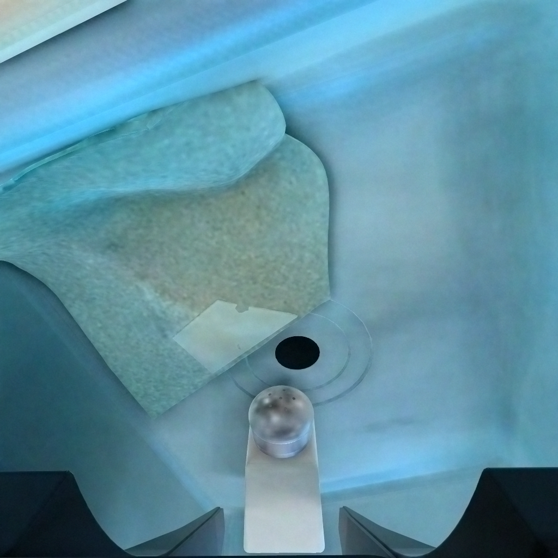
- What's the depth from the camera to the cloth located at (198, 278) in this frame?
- Looks like 12 cm.
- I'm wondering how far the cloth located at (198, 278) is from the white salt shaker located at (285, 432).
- About 6 cm.
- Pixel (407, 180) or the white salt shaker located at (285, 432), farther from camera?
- The white salt shaker located at (285, 432) is the farther one.
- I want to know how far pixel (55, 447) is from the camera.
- 12 cm from the camera.
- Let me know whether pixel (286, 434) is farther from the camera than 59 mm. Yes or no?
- Yes.
